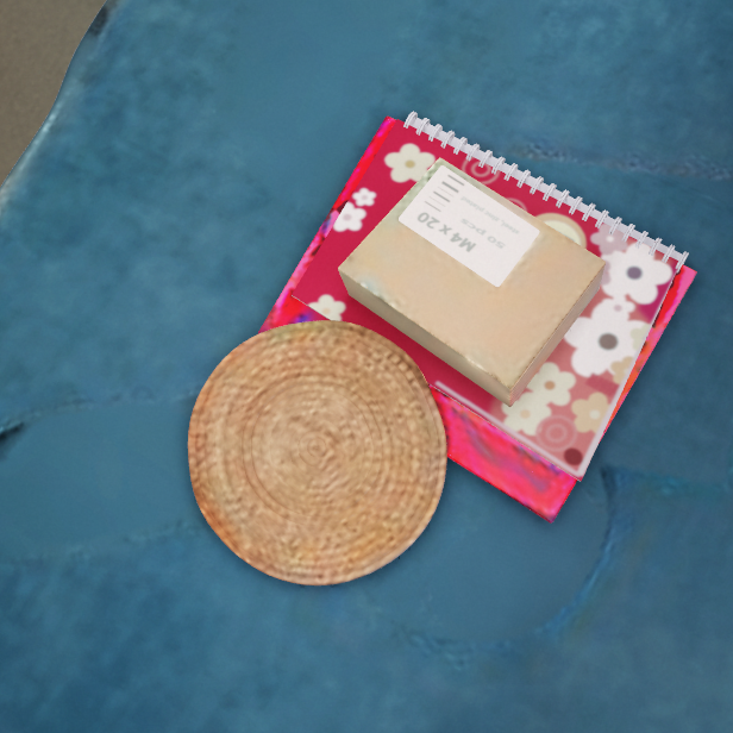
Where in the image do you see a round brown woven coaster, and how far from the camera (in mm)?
(358, 440), 765 mm

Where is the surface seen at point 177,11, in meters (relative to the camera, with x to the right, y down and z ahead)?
(-0.124, -0.233, 0.850)

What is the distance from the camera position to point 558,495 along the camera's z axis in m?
0.75

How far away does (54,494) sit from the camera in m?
0.79

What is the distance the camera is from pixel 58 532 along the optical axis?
782mm

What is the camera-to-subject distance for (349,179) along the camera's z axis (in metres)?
0.81

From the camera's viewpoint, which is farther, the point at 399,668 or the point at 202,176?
the point at 202,176

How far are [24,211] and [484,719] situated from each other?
1.392 feet

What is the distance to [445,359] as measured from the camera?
762 millimetres

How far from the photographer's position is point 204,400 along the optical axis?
0.78 meters

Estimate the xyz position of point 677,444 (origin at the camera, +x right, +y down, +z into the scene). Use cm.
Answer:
(18.1, 4.5, 75.5)

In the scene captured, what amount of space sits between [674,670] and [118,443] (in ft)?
1.16

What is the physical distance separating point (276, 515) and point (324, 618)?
0.07 metres

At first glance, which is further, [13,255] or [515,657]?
[13,255]

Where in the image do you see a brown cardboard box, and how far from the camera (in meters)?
(468, 286), 0.723 meters

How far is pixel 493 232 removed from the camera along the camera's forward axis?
2.387 feet

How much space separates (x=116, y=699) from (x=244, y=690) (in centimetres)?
7.6

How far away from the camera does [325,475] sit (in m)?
0.77
